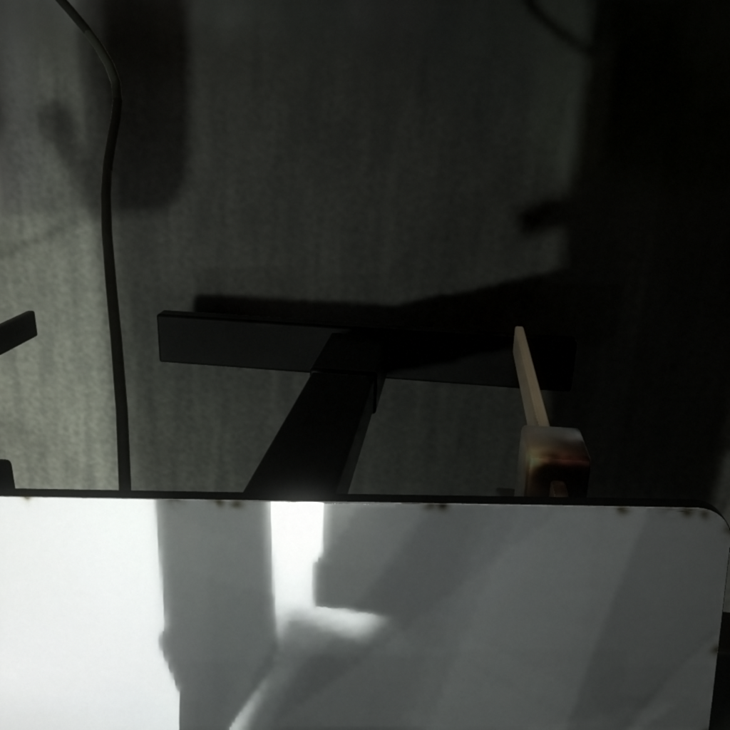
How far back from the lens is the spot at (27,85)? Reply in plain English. Maybe 1027 mm.
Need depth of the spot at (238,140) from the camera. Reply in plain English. Approximately 1020 mm.
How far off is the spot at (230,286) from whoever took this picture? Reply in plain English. The depth is 1093 mm.
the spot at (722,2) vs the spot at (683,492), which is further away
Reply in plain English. The spot at (683,492) is deeper.
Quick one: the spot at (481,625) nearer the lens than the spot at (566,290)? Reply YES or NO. YES
